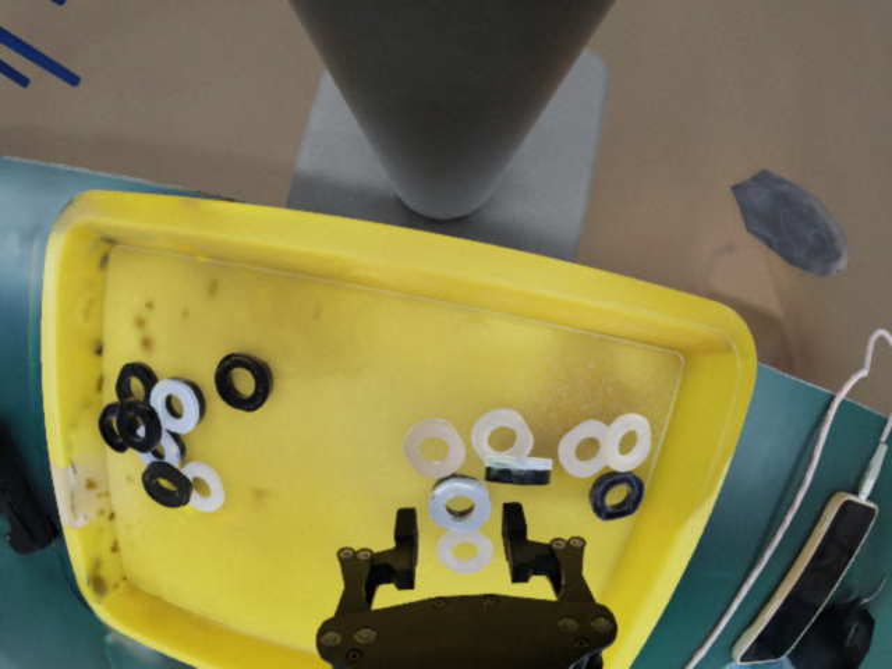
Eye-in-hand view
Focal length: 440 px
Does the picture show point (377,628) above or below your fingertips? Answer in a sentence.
In the picture, point (377,628) is below the fingertips.
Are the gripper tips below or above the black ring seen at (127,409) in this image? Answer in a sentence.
The gripper tips appear below the black ring seen at (127,409) in the image.
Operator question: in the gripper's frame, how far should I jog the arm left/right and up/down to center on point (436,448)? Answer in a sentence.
Aligning the claw with point (436,448) in the end effector's frame takes 0.009 m left and 0.026 m up.
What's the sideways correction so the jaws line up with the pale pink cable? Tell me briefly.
About 0.217 m right.
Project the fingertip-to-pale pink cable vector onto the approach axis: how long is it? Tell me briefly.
About 0.015 m.
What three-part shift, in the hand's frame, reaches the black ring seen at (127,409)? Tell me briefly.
Should be 0.159 m left, 0.044 m up and 0.012 m forward.
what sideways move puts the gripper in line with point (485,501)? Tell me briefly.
For point (485,501): 0.011 m right.
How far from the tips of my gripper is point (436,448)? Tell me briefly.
0.036 m from the fingertips.
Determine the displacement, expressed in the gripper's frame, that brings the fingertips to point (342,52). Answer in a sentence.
In the tool frame, the offset from the fingertips to point (342,52) is 0.050 m left, 0.200 m up and 0.045 m forward.
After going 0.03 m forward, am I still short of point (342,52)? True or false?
True
